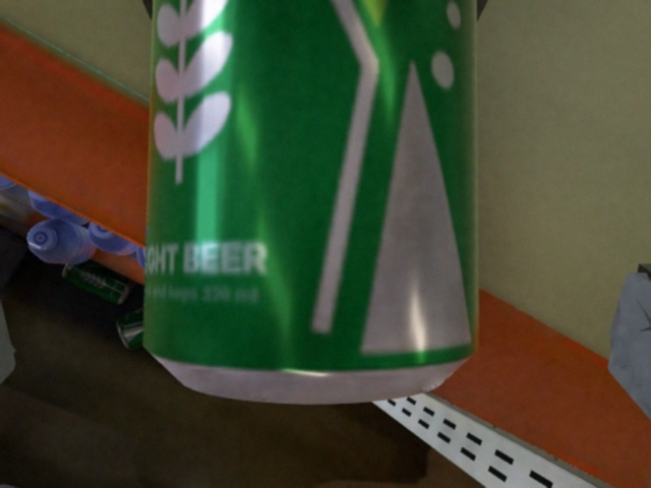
(1) From this vantage point, how far off is point x=471, y=296? No need to be exact. Say it as you would aloud.
Solution: nine centimetres
(2) Are the camera and the green can at x=363, y=220 separated by more than 11 centimetres?
Solution: no
(3) which one is more distant point x=26, y=248 or the small water bottle at x=53, y=247
Solution: point x=26, y=248
(4) Depth of point x=421, y=216 from the viewer? No need to be exact. Say it as you would aloud.
Solution: eight centimetres
(5) depth of point x=366, y=378
No need to be exact. Say it as you would aloud.
Solution: eight centimetres
